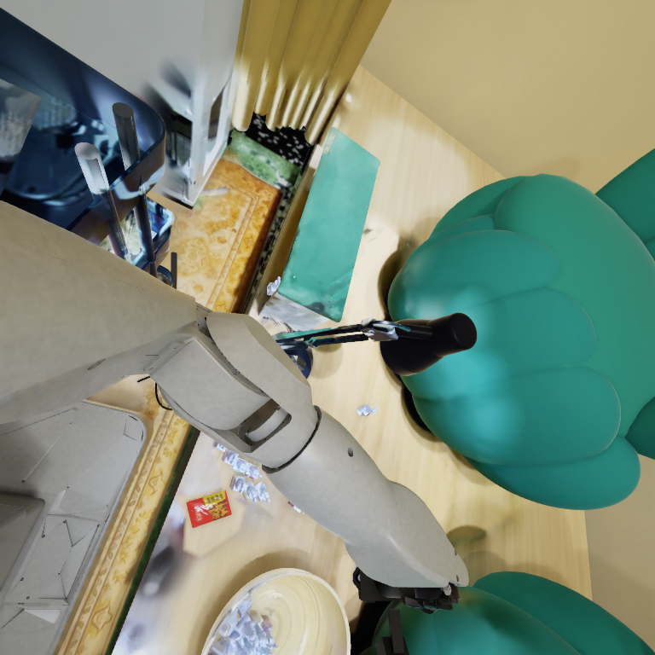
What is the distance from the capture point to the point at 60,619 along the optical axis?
49.0cm

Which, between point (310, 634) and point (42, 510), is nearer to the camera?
point (42, 510)

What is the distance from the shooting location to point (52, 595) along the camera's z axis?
493 mm

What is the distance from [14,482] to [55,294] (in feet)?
2.047

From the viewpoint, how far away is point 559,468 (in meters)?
0.602

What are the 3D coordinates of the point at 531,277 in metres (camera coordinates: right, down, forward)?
(0.393, -0.096, 0.568)

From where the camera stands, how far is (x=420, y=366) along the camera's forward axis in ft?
1.377

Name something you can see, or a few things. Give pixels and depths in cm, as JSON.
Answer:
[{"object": "black desk lamp", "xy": [406, 335], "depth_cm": 38.3}, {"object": "red snack wrapper", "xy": [222, 507], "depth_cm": 61.9}, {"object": "tall rectangular block", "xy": [343, 170], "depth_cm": 73.2}]

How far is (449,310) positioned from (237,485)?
578 mm

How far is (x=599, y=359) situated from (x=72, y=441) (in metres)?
0.998

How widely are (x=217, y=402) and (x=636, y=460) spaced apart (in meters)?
0.809

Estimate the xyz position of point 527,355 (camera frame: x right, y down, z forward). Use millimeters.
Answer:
(379, 53, 560)

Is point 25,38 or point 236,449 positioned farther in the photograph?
point 25,38

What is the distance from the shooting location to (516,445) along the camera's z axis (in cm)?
60.9

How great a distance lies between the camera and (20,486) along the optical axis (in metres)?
0.507

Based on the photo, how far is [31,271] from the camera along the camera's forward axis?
0.124 metres

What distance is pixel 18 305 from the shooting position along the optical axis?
11.7 centimetres

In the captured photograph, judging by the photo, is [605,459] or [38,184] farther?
[605,459]
